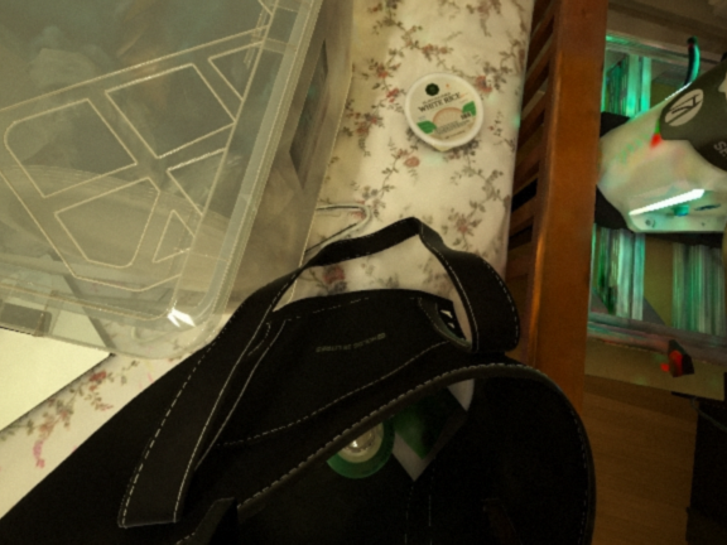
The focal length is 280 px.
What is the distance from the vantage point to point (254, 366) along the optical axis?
316 millimetres

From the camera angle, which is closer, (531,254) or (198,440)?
(198,440)

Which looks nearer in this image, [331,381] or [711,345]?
[331,381]

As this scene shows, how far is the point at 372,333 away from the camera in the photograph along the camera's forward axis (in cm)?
32.5

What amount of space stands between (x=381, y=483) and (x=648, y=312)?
0.429 metres

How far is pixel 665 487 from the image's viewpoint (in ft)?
3.677

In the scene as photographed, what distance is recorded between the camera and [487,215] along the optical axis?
47.6 centimetres

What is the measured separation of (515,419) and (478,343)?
106mm

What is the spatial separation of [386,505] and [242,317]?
26.8 cm

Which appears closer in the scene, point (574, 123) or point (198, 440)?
point (198, 440)

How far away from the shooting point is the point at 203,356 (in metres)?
0.205

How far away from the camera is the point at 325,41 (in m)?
0.325

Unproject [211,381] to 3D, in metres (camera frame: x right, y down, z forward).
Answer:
(-0.097, 0.071, 0.192)

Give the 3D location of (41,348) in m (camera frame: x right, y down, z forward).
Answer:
(-0.475, 0.114, 0.456)

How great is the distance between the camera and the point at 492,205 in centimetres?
47.9

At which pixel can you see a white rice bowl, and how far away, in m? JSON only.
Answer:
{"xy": [447, 116], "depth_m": 0.471}

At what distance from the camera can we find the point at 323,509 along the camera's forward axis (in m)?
0.347

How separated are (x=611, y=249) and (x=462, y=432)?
0.342 metres
